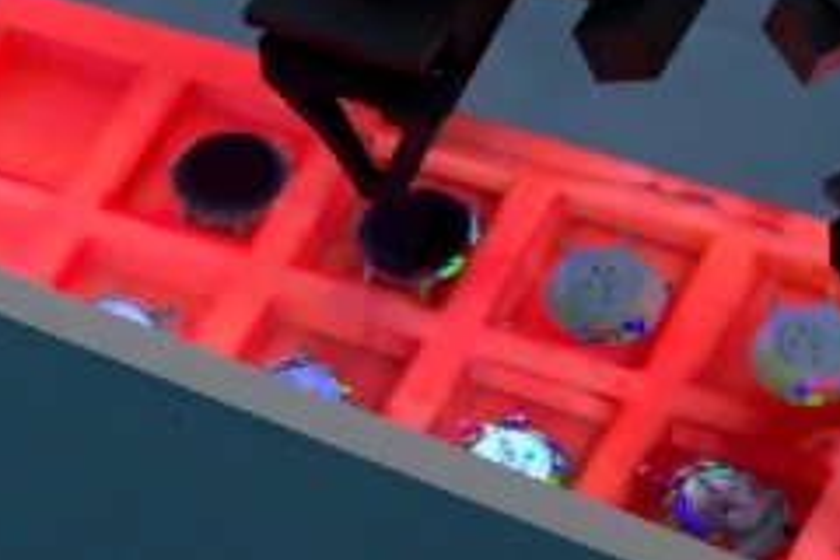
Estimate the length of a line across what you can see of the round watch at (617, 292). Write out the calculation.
Physical span ≈ 4.1 cm
Edge pixels: (557, 268), (664, 311)
Span in the image = √((664 - 557)² + (311 - 268)²) = 115 px
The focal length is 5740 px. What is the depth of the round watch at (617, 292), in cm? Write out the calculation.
Depth = focal length · physical span / span in the image = 5740 · 4.1 / 115 = 204.6 cm
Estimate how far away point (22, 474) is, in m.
1.401
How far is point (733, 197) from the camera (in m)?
2.029
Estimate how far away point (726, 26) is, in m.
3.325
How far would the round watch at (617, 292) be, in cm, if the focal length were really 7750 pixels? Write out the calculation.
Depth = focal length · physical span / span in the image = 7750 · 4.1 / 115 = 276.3 cm
